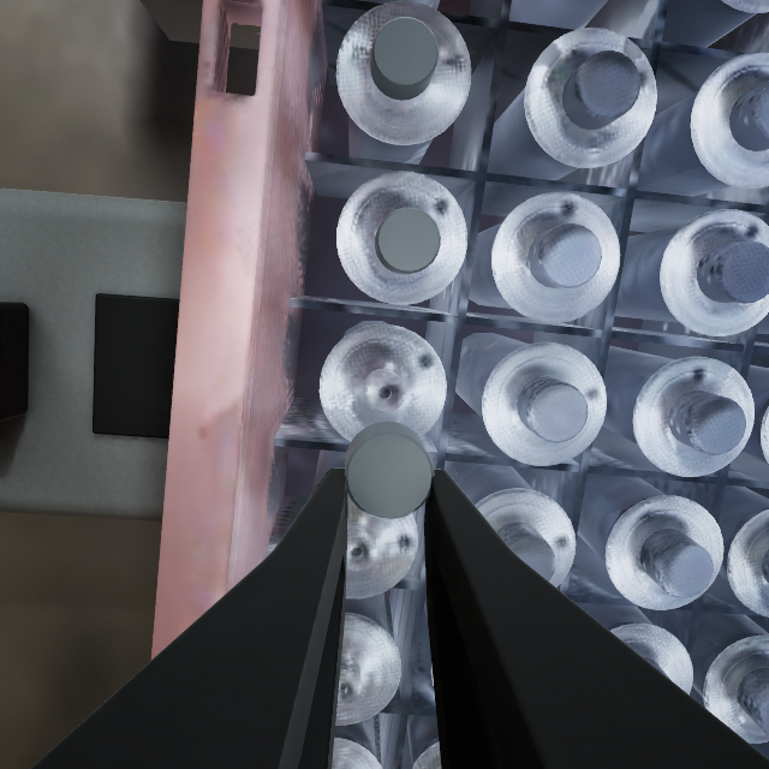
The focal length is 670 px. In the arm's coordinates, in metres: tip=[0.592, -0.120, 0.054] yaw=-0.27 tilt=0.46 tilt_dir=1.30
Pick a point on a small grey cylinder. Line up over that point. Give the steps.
Small grey cylinder: at (401, 72)
Going straight down, the gripper lands at: (381, 437)
Error right in the picture ~ 0.003 m
Error up in the picture ~ 0.086 m
Picture right, in the arm's axes = (cos(yaw), sin(yaw)) = (cos(-0.27), sin(-0.27)) = (0.964, -0.267)
Picture up, in the arm's axes = (-sin(yaw), cos(yaw)) = (0.267, 0.964)
Move = error right * picture right + error up * picture up = 0.003 * (0.964, -0.267) + 0.086 * (0.267, 0.964) = (0.026, 0.082) m
New position = tip + move = (0.592, -0.120) + (0.026, 0.082) = (0.618, -0.038) m
Length of the move = sqrt(0.026**2 + 0.082**2) = 0.086 m
Lined up before moving (within 0.02 m)? 0.086 >= 0.02, so no
